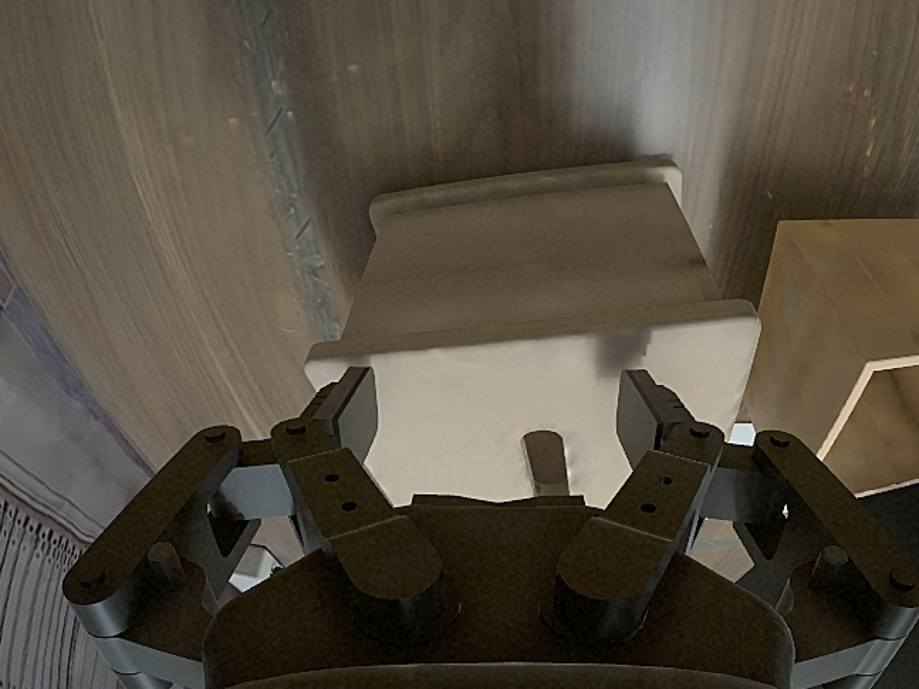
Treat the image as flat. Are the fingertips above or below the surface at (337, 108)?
Below
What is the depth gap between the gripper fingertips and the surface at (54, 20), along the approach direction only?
Around 60 mm
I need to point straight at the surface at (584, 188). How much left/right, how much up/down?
Right 40 mm; up 59 mm
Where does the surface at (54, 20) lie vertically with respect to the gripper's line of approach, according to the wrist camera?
Up 170 mm
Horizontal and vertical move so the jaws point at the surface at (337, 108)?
Left 72 mm; up 98 mm
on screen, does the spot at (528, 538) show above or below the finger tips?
Below
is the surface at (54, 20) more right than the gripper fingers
No
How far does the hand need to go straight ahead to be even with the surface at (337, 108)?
Around 90 mm
